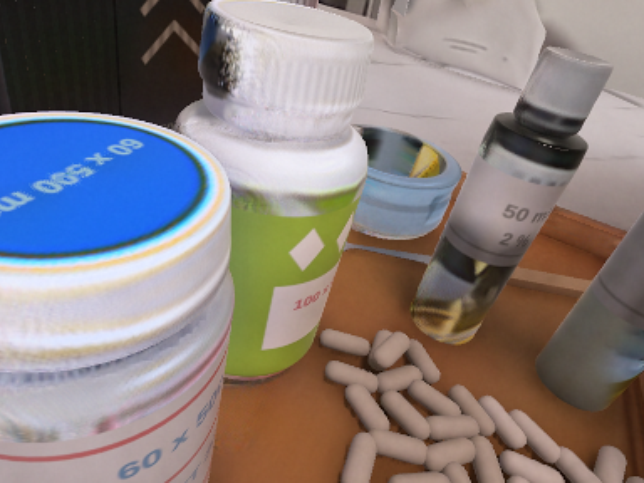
<question>From this vantage point, how far off is the spot at pixel (136, 202), in centimeters? Digits only.</question>
<answer>6.2</answer>
<question>What's the depth to the spot at pixel (36, 465), in centimeters? Digits only.</question>
<answer>6.1</answer>
<question>please estimate depth for the white pill at (358, 394)
(Unit: centimeters) Digits only.</question>
<answer>14.6</answer>
<question>Is the spot at pixel (493, 185) in front of the spot at pixel (264, 244), as seen from the camera? Write 1 for yes and 0 for no.</question>
<answer>0</answer>
<question>Range to the small dark bottle at (515, 151), in centimeters? Digits only.</question>
<answer>13.7</answer>
